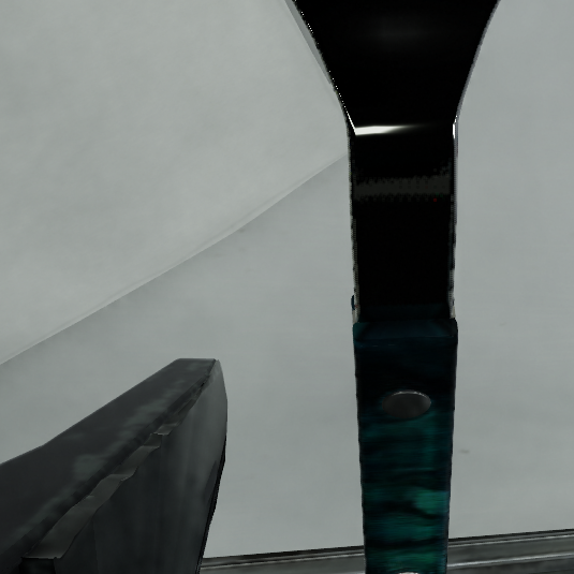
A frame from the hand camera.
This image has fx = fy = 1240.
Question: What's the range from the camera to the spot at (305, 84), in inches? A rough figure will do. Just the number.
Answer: 11

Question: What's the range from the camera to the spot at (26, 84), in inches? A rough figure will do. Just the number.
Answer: 11

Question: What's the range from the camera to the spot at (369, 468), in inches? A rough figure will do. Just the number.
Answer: 6

